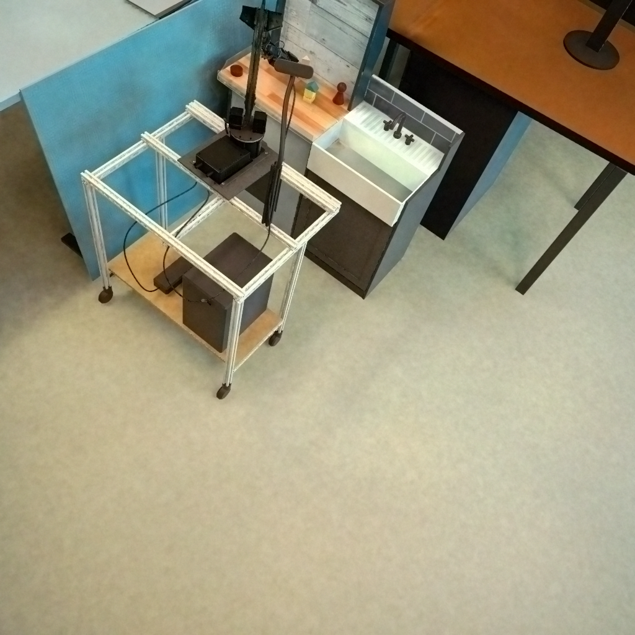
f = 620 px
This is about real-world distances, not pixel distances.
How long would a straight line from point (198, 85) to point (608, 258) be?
181 cm
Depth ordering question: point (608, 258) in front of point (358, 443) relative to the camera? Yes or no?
No
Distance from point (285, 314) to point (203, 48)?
88 cm
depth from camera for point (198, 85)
203 cm
